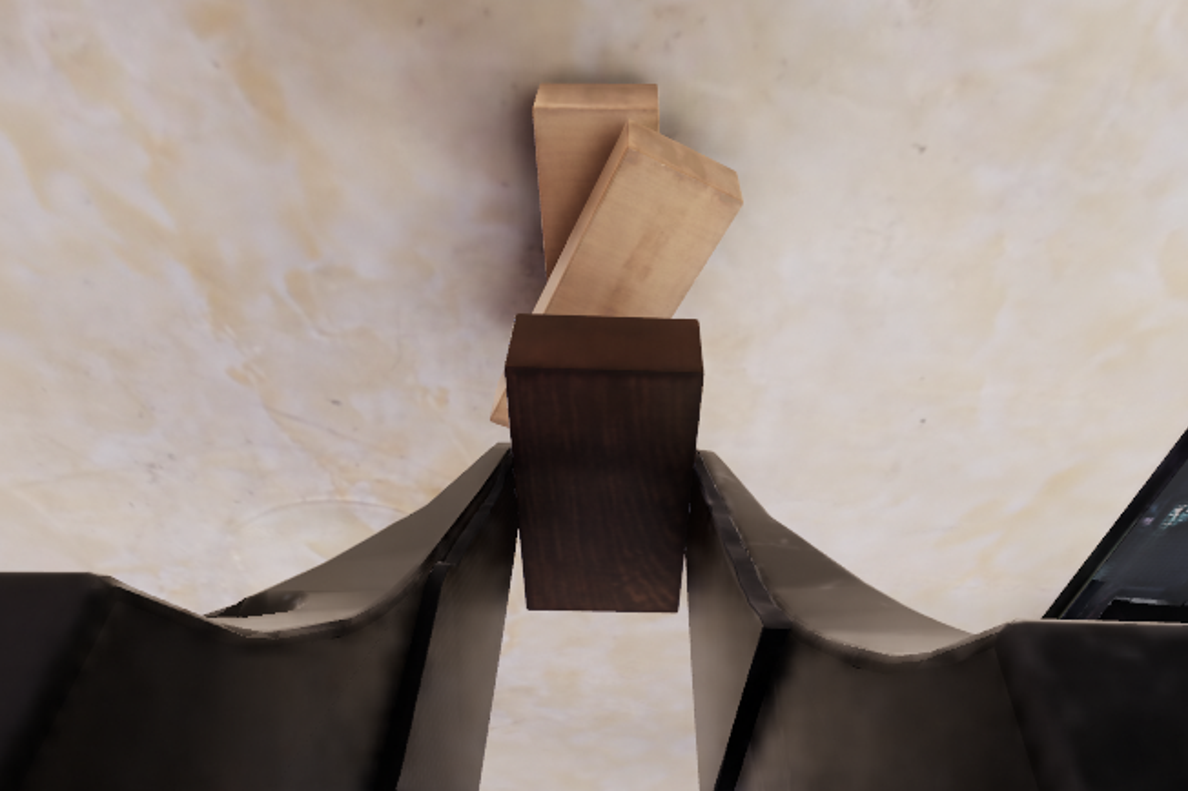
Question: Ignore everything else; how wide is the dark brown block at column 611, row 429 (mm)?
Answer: 30

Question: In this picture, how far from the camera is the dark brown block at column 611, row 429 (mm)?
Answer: 126

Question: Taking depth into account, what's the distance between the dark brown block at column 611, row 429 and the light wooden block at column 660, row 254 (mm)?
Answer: 50

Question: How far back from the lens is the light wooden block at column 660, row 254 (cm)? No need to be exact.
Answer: 16

